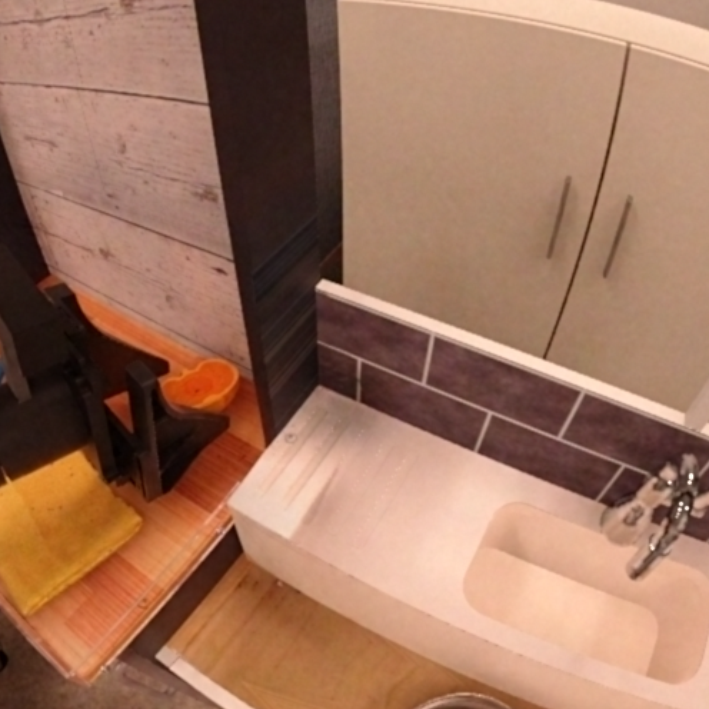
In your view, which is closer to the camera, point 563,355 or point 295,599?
point 295,599

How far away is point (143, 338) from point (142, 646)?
26.4 cm

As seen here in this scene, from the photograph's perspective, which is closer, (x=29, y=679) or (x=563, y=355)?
(x=29, y=679)

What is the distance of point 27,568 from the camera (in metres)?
0.284

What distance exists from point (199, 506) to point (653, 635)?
1.156 feet

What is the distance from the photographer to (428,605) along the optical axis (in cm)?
28.0

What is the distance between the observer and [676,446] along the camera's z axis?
0.856 feet

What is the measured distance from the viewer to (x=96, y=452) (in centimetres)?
28.2

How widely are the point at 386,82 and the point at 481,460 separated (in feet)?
2.133

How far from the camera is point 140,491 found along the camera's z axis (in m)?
0.307

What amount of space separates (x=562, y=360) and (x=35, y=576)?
92.2 centimetres

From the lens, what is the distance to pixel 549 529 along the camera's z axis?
1.087ft

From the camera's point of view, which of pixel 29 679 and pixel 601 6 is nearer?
pixel 29 679

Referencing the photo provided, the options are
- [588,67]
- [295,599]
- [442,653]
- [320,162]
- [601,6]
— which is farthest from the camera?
[320,162]

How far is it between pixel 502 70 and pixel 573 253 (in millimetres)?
315

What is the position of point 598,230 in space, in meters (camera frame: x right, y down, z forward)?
(0.391, -0.181, 0.764)

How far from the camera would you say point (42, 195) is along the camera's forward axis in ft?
1.329

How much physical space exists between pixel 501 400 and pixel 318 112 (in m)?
0.919

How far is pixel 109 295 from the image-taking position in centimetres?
45.6

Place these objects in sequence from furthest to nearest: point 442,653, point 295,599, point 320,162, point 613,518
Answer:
point 320,162 > point 295,599 > point 442,653 > point 613,518

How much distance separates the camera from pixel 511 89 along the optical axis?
680 millimetres

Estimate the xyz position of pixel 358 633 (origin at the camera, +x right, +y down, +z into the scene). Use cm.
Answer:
(0.9, 20.7, 35.7)

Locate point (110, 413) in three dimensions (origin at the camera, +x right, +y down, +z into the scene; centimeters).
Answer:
(-14.6, 3.9, 29.5)
